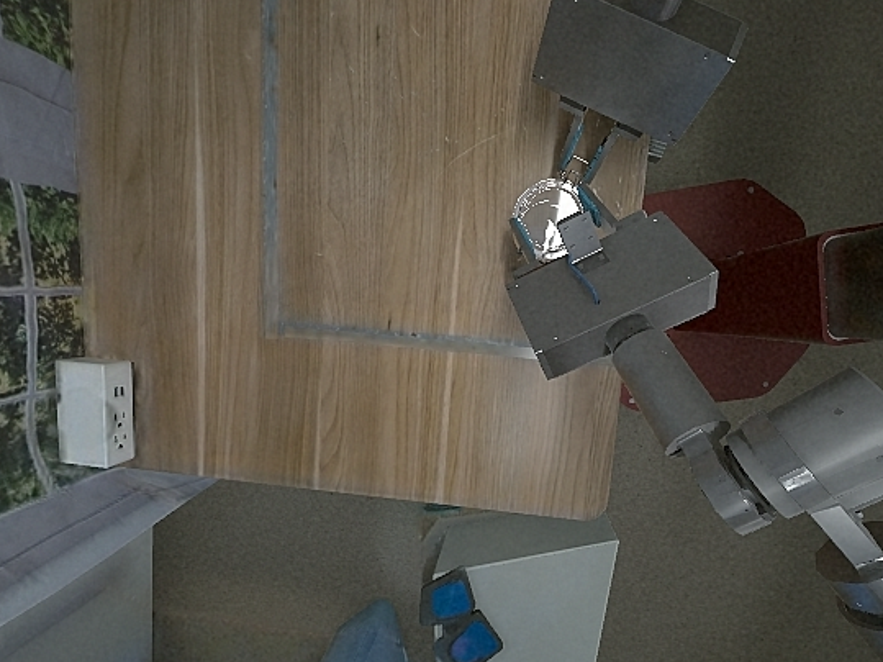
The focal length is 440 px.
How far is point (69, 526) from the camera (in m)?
0.577
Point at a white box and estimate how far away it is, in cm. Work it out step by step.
Pixel: (97, 435)
Opposite edges: (95, 357), (95, 467)
Size in pixels = 467 - 357 = 110 px
Real size ~ 14.6 cm
Distance = focal length * real size / size in pixels = 440 * 14.6 / 110 = 58.4 cm
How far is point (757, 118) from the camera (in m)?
1.285
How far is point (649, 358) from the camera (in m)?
0.306
